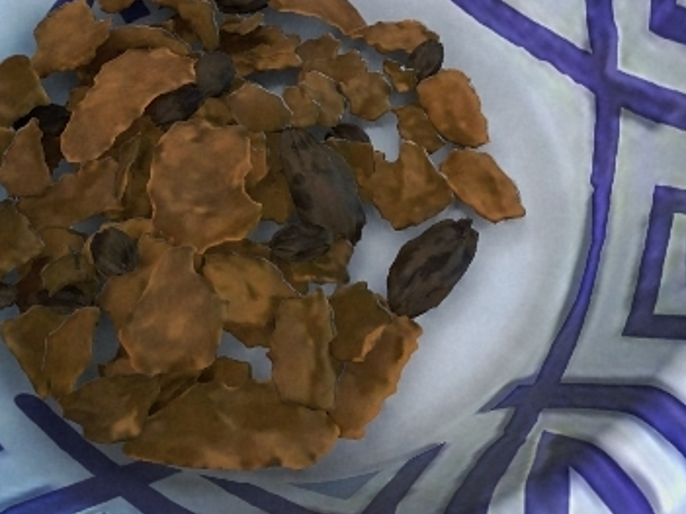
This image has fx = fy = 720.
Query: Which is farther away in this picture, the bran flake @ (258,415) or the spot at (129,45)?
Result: spot at (129,45)
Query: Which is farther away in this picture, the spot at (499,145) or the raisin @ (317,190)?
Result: spot at (499,145)
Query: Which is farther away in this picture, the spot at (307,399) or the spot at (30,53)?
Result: spot at (30,53)
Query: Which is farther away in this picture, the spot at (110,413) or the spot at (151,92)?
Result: spot at (151,92)
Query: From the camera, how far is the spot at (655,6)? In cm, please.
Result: 11
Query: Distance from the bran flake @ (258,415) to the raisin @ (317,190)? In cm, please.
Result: 4
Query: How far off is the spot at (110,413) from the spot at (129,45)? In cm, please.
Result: 7
